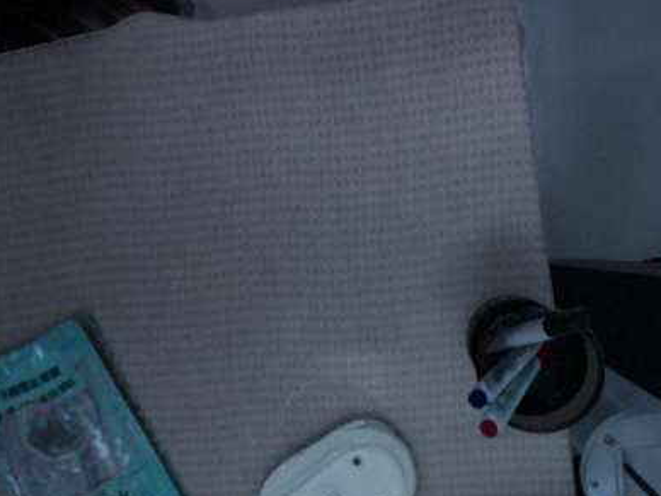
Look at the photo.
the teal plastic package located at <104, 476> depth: 42.2 cm.
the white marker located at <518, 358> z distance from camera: 29.4 cm.
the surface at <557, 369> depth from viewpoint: 33.7 cm.
